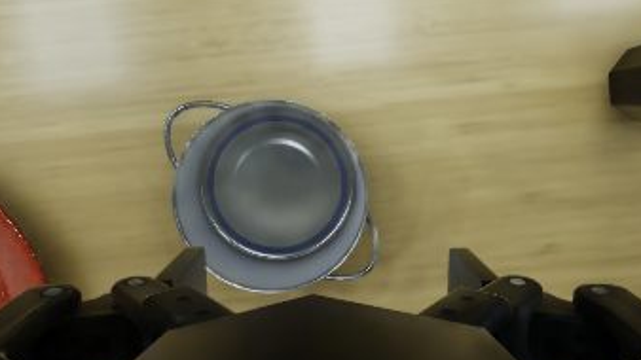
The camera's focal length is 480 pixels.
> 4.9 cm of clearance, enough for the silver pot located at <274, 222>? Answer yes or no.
No.
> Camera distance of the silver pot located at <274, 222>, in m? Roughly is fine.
~0.34 m.
